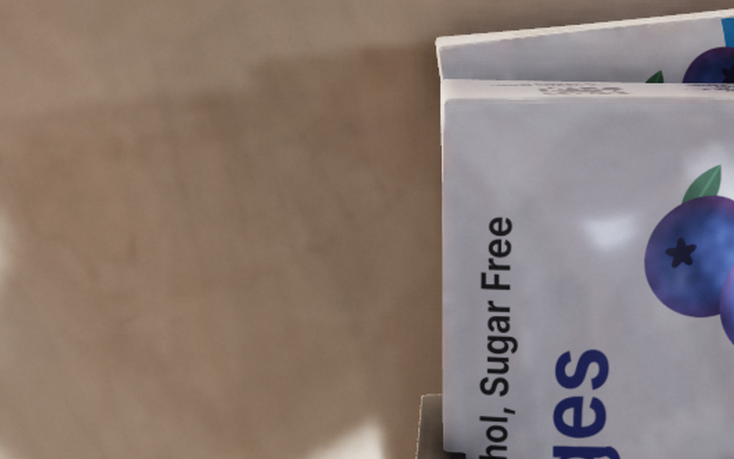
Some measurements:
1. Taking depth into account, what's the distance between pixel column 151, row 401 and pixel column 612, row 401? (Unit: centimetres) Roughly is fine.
12
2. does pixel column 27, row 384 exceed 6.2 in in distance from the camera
yep
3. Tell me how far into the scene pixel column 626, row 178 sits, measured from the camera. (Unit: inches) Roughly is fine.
5
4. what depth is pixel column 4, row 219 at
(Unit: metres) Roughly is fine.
0.21
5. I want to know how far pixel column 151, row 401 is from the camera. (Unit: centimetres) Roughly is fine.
22
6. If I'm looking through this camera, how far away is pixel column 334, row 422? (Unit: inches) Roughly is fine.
8
